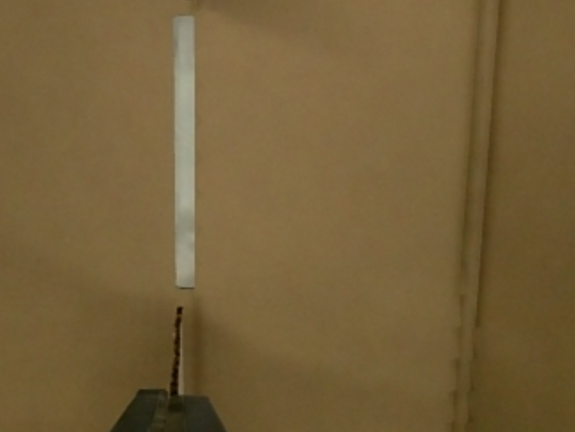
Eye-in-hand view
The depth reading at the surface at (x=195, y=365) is 20 cm.
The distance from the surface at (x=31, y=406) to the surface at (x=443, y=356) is 10 cm.
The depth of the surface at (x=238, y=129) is 20 cm.
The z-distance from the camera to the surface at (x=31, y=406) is 20 cm.
